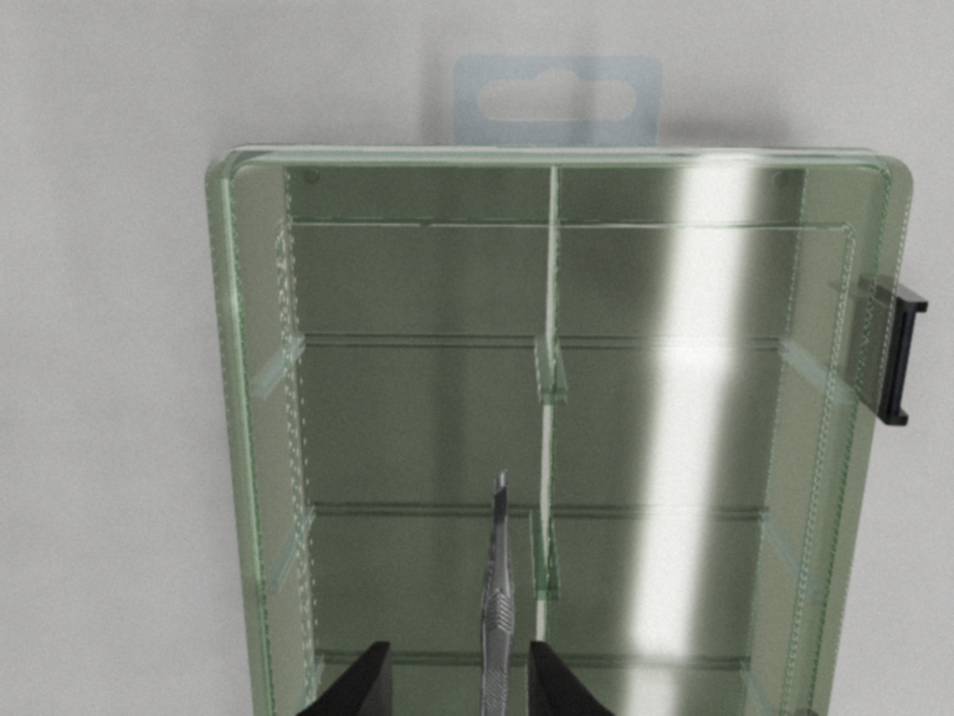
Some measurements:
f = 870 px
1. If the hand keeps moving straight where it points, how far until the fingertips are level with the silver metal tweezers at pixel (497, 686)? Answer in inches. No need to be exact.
1 in along the approach axis.
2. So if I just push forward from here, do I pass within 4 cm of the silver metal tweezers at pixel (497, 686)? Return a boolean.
True
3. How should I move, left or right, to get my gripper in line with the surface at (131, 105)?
Left for the surface at (131, 105).
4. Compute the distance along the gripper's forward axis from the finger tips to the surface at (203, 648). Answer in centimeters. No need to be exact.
I'd say 8 cm.
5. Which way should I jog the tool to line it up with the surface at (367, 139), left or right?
The answer is left.
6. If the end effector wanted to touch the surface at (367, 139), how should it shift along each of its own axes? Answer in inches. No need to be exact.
The gripper should go 1 in left, 4 in up and 3 in forward.
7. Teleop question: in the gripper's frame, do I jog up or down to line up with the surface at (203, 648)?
It's down.
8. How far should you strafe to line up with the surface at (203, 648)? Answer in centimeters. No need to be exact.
Close to 8 cm left.
